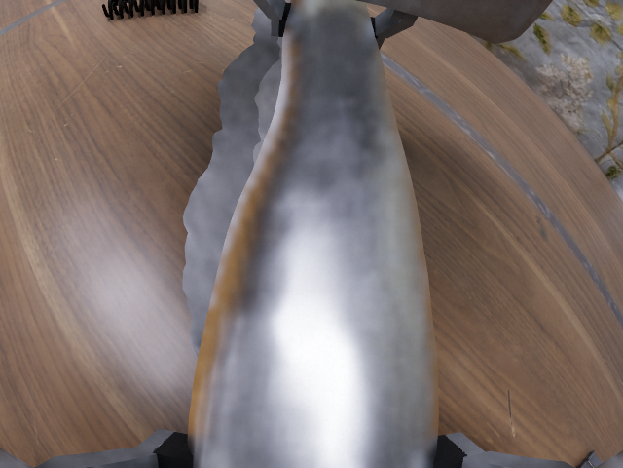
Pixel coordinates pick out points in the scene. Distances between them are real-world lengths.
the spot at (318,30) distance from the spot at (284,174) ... 78 mm
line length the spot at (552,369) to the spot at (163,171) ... 332 mm
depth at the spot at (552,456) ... 159 mm
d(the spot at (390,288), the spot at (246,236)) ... 37 mm
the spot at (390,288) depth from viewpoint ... 67 mm
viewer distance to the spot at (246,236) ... 77 mm
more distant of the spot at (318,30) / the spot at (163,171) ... the spot at (163,171)
